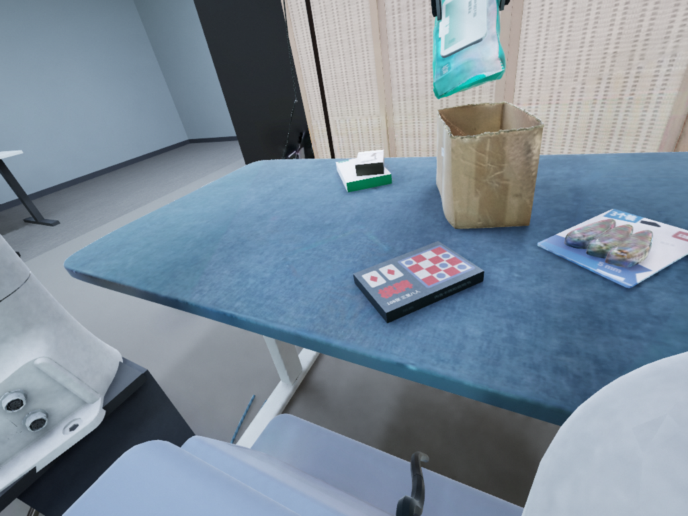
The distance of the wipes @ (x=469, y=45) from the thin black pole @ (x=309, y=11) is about 99.0 cm.
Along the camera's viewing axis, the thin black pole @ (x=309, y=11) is 116.5 cm out.
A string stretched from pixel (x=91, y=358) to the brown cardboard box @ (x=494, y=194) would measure 57.0 cm.
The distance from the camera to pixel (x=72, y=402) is 32.2 cm.
